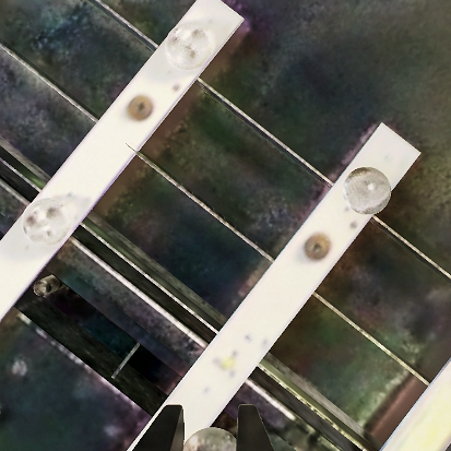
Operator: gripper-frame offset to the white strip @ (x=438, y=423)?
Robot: Right: 7.2 centimetres / down: 3.0 centimetres / forward: 2.3 centimetres.
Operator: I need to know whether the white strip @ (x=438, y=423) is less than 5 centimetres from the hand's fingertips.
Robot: No.
